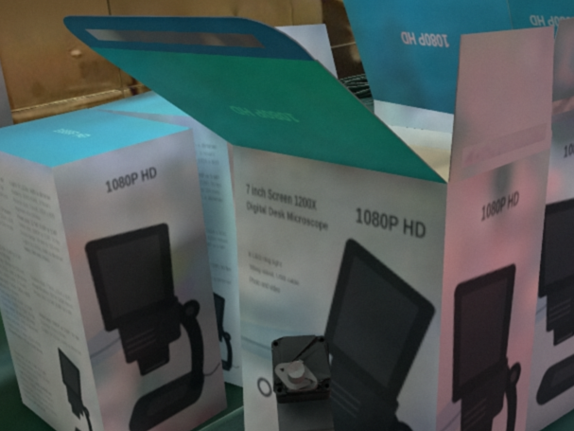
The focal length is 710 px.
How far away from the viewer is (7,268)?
545 mm

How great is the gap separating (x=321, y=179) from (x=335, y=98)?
0.107 m

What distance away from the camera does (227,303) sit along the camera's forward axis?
58.9 centimetres

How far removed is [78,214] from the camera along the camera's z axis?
0.455 m

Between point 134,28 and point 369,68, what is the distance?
0.271 m

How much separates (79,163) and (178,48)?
0.181 m

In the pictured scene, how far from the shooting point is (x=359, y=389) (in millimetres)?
395

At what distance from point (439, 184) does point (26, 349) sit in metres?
0.386

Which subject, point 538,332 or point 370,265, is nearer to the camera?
point 370,265

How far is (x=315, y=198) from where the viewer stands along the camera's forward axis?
1.266ft

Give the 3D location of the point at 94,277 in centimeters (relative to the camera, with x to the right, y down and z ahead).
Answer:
(-12.7, 4.1, 47.3)

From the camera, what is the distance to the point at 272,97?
304 mm

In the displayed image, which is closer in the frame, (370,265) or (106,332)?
(370,265)

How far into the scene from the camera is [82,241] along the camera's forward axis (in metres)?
0.461

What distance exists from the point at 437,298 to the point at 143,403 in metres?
0.270

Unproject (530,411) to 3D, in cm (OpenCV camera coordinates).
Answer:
(17.6, 14.1, 51.6)

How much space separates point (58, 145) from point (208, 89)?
197mm

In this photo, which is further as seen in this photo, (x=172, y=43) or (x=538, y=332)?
(x=538, y=332)

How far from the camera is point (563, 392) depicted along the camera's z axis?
1.760ft

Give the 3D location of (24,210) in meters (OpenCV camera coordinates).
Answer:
(-0.179, -0.003, 0.487)

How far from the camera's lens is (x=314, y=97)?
28.3cm

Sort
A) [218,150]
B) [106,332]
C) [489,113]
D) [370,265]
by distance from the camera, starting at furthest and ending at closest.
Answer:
1. [218,150]
2. [106,332]
3. [370,265]
4. [489,113]

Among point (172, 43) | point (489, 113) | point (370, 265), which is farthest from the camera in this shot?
point (370, 265)
